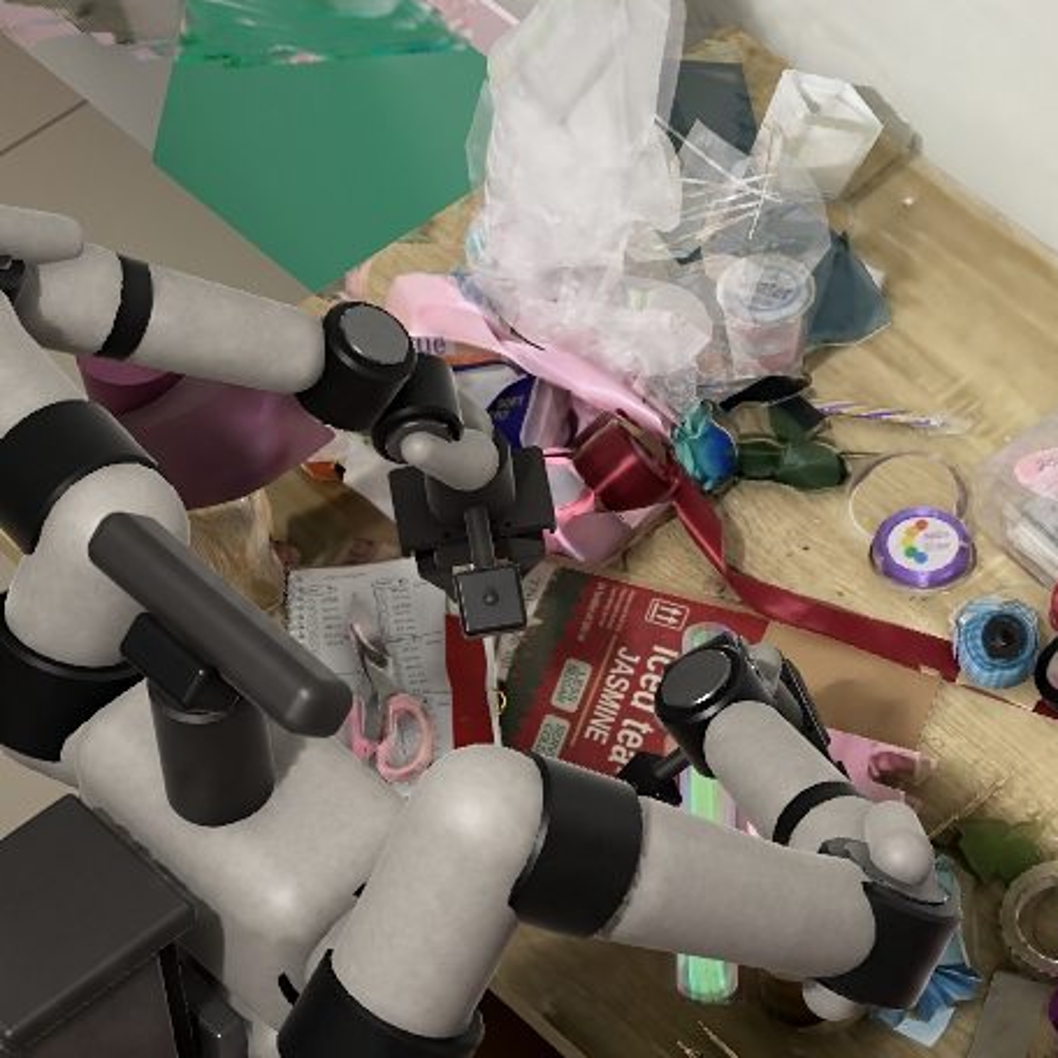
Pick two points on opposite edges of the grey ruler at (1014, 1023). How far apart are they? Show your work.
Actual span ≈ 3.6 cm
Endpoints: (981, 1012), (1034, 1030)
Span in the image = √((1034 - 981)² + (1030 - 1012)²) = 56 px
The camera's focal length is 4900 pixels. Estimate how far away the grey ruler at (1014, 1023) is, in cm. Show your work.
Distance = focal length × actual span / span in the image = 4900 × 3.6 / 56 = 315.0 cm
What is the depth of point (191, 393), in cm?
333.1
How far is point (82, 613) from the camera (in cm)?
268.0
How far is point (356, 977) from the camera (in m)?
2.571
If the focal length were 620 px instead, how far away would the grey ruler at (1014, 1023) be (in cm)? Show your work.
Distance = focal length × actual span / span in the image = 620 × 3.6 / 56 = 39.9 cm
